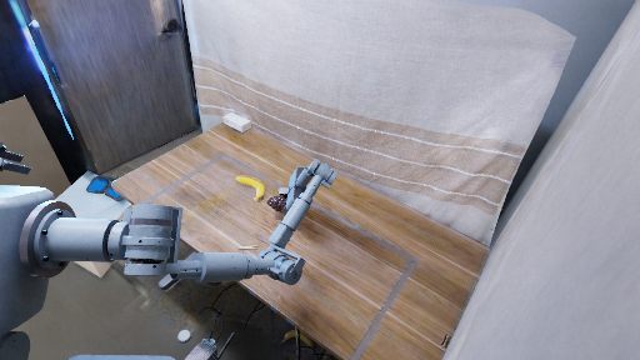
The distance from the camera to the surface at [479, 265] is 1.41 m.
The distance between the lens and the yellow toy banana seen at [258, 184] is 1.60 m.
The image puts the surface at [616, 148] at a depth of 0.51 m.
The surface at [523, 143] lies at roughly 1.21 m from the camera.
